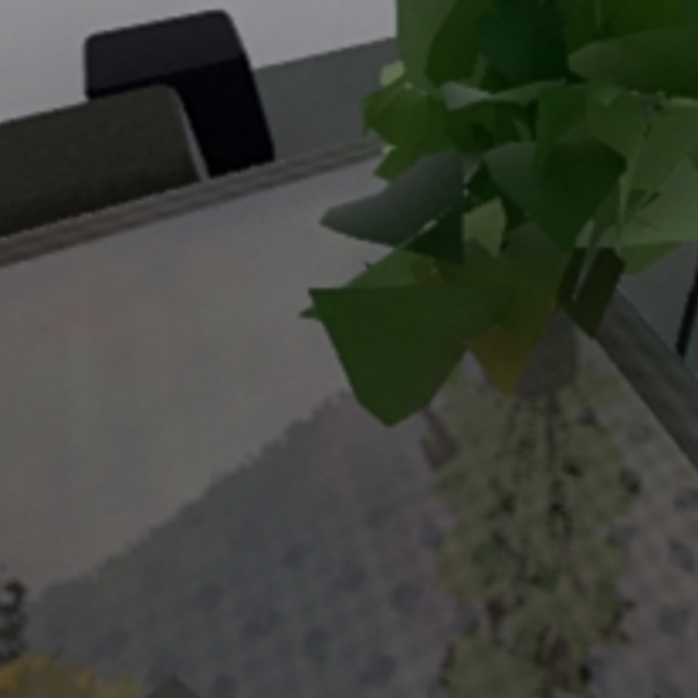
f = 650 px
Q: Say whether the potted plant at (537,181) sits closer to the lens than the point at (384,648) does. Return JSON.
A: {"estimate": true}
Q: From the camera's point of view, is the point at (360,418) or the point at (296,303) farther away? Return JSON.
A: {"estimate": "point at (296,303)"}
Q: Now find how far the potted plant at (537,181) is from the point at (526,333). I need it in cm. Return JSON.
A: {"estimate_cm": 4.1}
